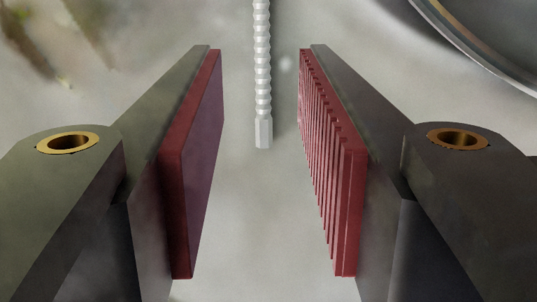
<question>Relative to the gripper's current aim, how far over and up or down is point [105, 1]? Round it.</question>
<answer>Left: 0.05 m, up: 0.02 m</answer>
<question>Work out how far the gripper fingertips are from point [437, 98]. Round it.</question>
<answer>About 0.07 m</answer>
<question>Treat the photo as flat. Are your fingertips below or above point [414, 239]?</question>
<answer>Above</answer>
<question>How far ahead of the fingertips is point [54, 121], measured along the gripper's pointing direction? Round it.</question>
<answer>About 0.03 m</answer>
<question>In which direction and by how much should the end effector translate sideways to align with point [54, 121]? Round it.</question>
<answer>Left: 0.07 m</answer>
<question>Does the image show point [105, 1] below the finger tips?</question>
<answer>No</answer>
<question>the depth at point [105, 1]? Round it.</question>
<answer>About 0.14 m</answer>
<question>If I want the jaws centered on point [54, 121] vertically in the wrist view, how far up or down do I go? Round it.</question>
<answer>Down: 0.02 m</answer>
